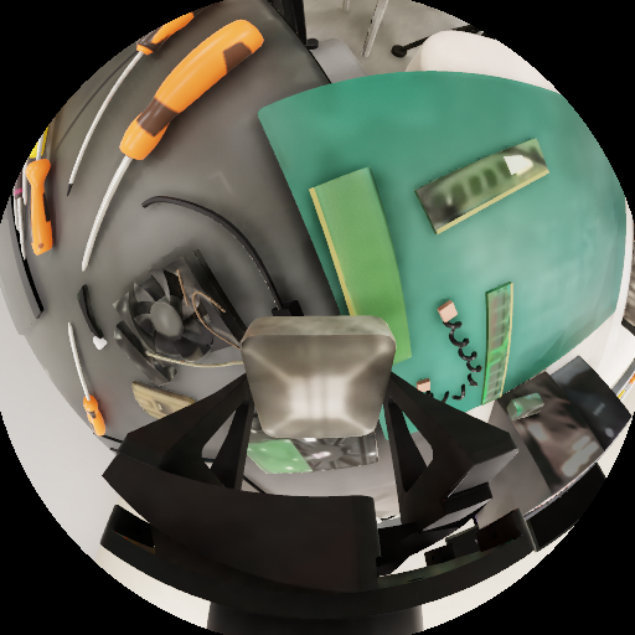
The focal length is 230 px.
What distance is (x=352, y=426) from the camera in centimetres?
12.0

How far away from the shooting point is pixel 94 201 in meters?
0.11

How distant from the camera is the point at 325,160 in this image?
0.351ft

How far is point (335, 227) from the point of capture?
12.1 centimetres

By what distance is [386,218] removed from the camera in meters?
0.12

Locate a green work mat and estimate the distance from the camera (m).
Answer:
[334, 133], 0.099 m

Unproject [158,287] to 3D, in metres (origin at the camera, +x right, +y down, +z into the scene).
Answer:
(-0.125, -0.024, 0.147)

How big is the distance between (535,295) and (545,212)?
75 millimetres

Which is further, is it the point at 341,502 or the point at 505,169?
the point at 505,169

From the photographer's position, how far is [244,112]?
0.320 ft

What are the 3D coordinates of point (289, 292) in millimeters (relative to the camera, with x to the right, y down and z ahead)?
(-19, -17, 154)

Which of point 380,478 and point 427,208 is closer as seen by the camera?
point 427,208

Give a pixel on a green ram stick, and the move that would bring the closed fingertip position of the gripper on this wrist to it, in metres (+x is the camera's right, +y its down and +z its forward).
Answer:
[515, 170], offset (0.138, -0.137, -0.026)

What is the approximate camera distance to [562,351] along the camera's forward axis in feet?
0.55

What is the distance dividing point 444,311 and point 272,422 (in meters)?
0.13

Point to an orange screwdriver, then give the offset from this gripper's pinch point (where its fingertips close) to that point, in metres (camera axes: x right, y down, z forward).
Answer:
(169, 106), offset (-0.091, -0.164, -0.044)

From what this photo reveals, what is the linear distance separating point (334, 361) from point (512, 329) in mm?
179

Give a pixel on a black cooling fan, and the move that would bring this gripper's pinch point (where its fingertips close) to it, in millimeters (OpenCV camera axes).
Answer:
(160,321), offset (-121, -31, 28)

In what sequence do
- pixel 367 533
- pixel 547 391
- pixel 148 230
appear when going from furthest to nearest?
pixel 547 391 → pixel 148 230 → pixel 367 533

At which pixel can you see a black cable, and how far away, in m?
(295, 308), 0.152 m

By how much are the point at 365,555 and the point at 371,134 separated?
0.545 feet

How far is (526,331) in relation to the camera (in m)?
0.15
